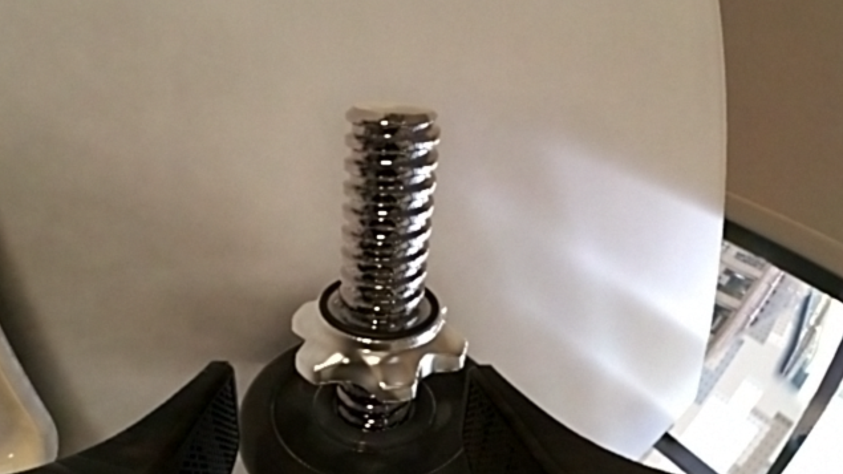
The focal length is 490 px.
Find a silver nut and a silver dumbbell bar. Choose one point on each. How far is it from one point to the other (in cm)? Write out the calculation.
Silver nut: pixel (325, 333), depth ≈ 13.2 cm
Silver dumbbell bar: pixel (373, 166), depth ≈ 11.4 cm
Difference in the image plane ≈ 4.6 cm
Depth difference = 13.2 - 11.4 = 1.8 cm
Straight-line distance = sqrt(difference in the image plane^2 + depth difference^2) = sqrt(4.6^2 + 1.8^2) = 4.9 cm
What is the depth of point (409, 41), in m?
0.163
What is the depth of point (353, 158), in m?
0.119
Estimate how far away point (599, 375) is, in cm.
32.6
